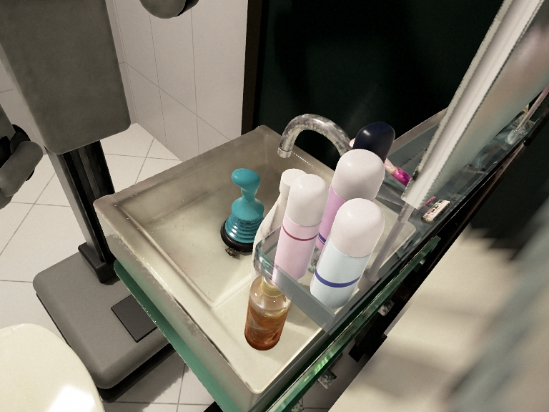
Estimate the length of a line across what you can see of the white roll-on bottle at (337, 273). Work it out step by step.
Physical span ≈ 2.9 cm
Edge pixels: (316, 264), (357, 282)
Apparent span = √((357 − 316)² + (282 − 264)²) = 45 px
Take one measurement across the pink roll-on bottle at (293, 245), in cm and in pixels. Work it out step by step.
Physical span ≈ 2.5 cm
Edge pixels: (278, 241), (313, 250)
Apparent span = √((313 − 278)² + (250 − 241)²) = 36 px
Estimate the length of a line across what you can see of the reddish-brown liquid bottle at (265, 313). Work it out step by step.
Physical span ≈ 4.5 cm
Edge pixels: (247, 308), (285, 320)
Apparent span = √((285 − 247)² + (320 − 308)²) = 40 px
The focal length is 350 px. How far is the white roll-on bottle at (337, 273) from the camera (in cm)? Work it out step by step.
Depth = focal length × physical span / apparent span = 350 × 2.9 / 45 = 22.6 cm
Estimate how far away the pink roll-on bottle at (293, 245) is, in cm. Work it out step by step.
Depth = focal length × physical span / apparent span = 350 × 2.5 / 36 = 24.3 cm
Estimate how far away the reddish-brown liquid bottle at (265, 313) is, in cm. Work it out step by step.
Depth = focal length × physical span / apparent span = 350 × 4.5 / 40 = 39.4 cm
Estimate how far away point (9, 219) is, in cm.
152.2
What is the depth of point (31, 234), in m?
1.483
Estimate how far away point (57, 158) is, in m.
0.805
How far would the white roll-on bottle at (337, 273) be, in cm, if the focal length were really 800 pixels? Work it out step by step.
Depth = focal length × physical span / apparent span = 800 × 2.9 / 45 = 51.6 cm
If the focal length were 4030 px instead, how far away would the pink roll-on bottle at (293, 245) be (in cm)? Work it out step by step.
Depth = focal length × physical span / apparent span = 4030 × 2.5 / 36 = 279.9 cm
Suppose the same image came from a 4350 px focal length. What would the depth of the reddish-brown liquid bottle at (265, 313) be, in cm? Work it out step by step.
Depth = focal length × physical span / apparent span = 4350 × 4.5 / 40 = 489.4 cm
